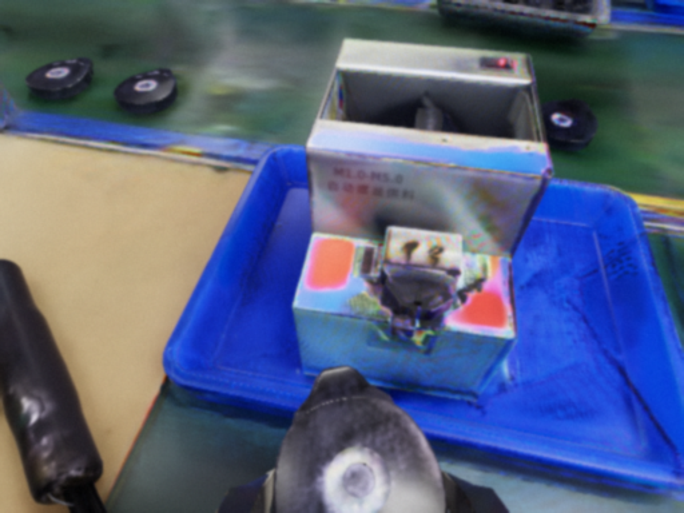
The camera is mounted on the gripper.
- Distance (the rectangular box at (x=396, y=140), the black electric screwdriver at (x=47, y=384)): 25.7 centimetres
- Distance (the surface at (x=119, y=135), the surface at (x=585, y=325)): 48.8 centimetres
- Distance (the surface at (x=36, y=48), the surface at (x=132, y=90)): 22.9 centimetres
